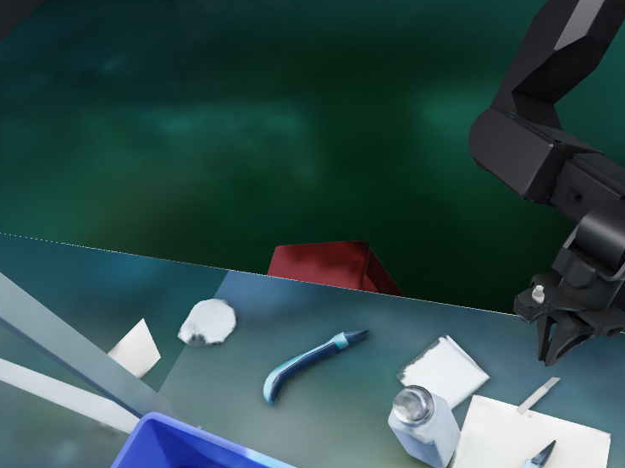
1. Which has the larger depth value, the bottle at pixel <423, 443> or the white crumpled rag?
white crumpled rag
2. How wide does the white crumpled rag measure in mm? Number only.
103
